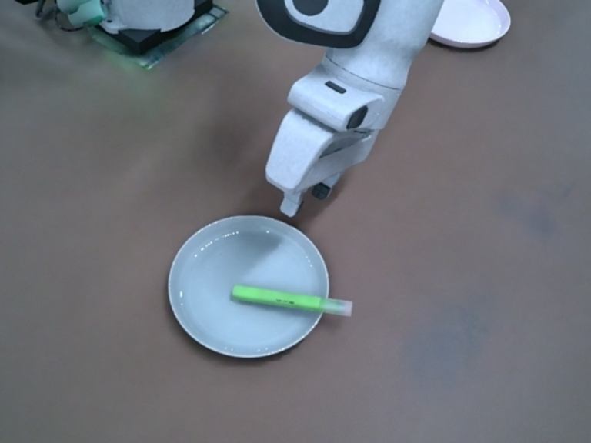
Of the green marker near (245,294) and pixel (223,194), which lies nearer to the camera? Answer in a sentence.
Of pixel (223,194) and the green marker near (245,294), the one nearer the lens is the green marker near (245,294).
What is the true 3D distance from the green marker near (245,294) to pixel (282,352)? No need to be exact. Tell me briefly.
Straight-line distance, the green marker near (245,294) to pixel (282,352): 3 inches.
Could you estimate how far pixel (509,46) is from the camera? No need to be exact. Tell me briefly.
Pixel (509,46) lies at roughly 38 inches from the camera.
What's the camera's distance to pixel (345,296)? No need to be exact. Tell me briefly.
Along the camera's viewing axis, pixel (345,296) is 26 inches out.
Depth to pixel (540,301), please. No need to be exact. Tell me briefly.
The depth of pixel (540,301) is 26 inches.
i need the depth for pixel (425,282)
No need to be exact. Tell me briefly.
The z-distance from the camera to pixel (425,282) is 26 inches.
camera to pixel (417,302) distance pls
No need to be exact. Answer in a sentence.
From where the picture was taken, pixel (417,302) is about 26 inches away.
